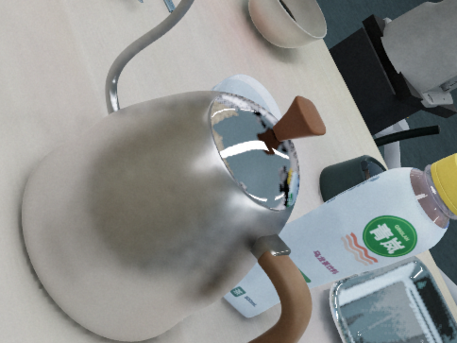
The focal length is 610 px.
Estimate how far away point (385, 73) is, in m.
1.067
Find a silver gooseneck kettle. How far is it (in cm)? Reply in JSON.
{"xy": [93, 205], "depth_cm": 36.6}
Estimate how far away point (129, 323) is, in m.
0.398
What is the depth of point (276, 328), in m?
0.349
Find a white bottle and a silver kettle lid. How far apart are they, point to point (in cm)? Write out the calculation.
White bottle: pixel (319, 241), depth ≈ 44.9 cm
Silver kettle lid: pixel (269, 152), depth ≈ 34.8 cm
Difference in the image plane ≈ 8.5 cm
Depth difference = 44.9 − 34.8 = 10.1 cm
Distance = √(difference in the image plane² + depth difference²) = √(8.5² + 10.1²) = 13.2 cm
